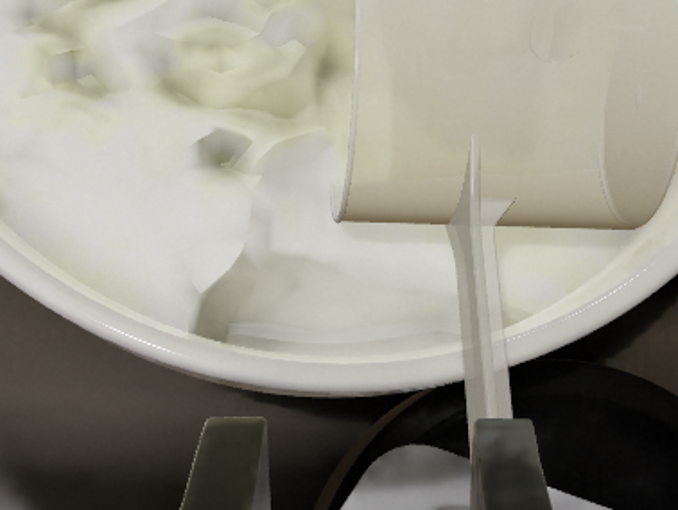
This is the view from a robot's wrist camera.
The translucent scoop at pixel <585, 72> — depth?
A) 0.115 m
B) 0.176 m
B)

Pick the nearer of the point at <115, 404> and the point at <314, 4>.
A) the point at <314, 4>
B) the point at <115, 404>
A)

Roughly how far is the point at <185, 119> from the translucent scoop at pixel <585, 72> in the actual scene?
A) 0.065 m
B) 0.135 m
A)

Estimate how far from the lens the point at <185, 11> is.
A) 0.105 m
B) 0.201 m
C) 0.054 m
B)

